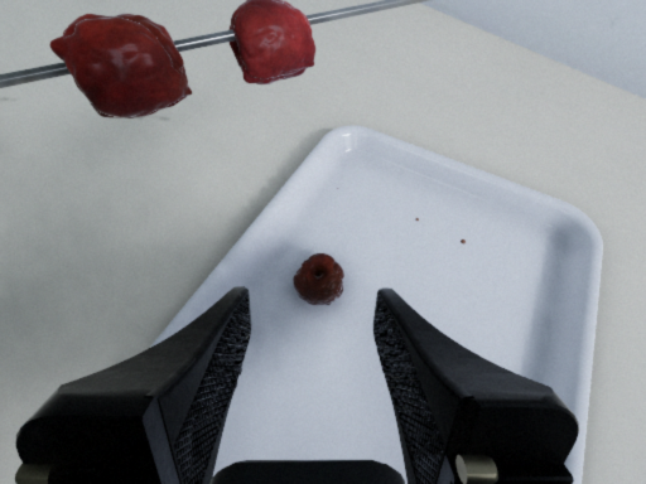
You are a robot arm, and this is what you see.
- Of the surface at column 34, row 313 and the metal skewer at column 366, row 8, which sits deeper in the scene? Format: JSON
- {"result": "surface at column 34, row 313"}
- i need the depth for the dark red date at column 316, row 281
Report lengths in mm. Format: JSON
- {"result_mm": 158}
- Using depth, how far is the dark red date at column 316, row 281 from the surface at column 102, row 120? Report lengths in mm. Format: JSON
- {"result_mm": 240}
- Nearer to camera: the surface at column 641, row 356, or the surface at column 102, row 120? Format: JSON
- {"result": "surface at column 641, row 356"}
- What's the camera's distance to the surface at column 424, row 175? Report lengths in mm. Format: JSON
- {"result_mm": 223}
